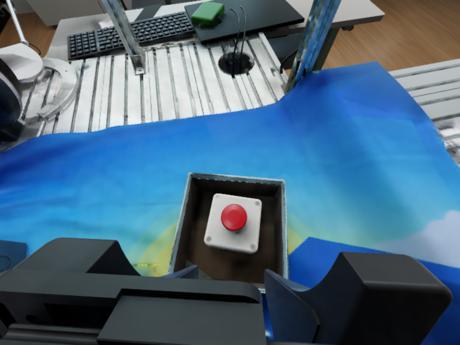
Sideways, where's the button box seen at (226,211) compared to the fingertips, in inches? 0.4 in to the left
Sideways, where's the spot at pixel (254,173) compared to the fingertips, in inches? 1.4 in to the right
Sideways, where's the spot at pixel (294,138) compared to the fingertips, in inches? 4.8 in to the right
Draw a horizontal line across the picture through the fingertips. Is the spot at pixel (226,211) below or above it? above
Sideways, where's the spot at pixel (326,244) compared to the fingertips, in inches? 6.0 in to the right
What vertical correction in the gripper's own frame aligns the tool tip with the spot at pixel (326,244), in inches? 3.8 in down
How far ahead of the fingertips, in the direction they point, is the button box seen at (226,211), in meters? around 0.088 m
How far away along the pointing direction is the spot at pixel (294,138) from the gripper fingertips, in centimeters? around 29.1 cm
